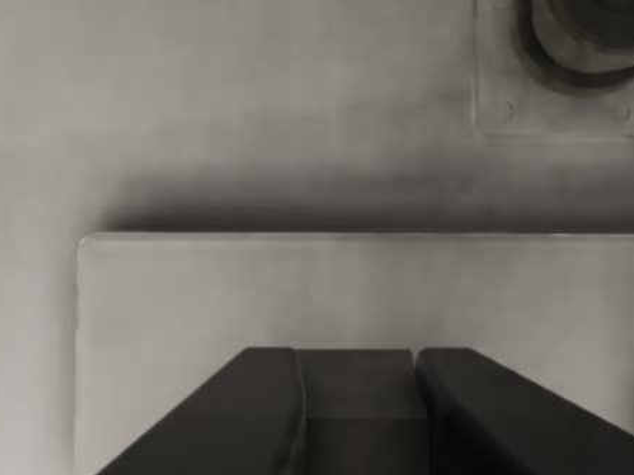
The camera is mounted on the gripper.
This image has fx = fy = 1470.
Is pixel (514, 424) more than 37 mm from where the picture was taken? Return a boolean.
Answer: true
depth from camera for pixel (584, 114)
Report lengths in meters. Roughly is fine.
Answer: Roughly 0.16 m.
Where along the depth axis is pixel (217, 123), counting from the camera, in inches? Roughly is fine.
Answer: 6 in, roughly.
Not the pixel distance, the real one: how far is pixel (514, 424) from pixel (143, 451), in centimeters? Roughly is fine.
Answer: Roughly 2 cm in a straight line.
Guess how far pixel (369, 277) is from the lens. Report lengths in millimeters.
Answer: 148 mm or so.
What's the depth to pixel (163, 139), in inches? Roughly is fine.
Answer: 6 in, roughly.
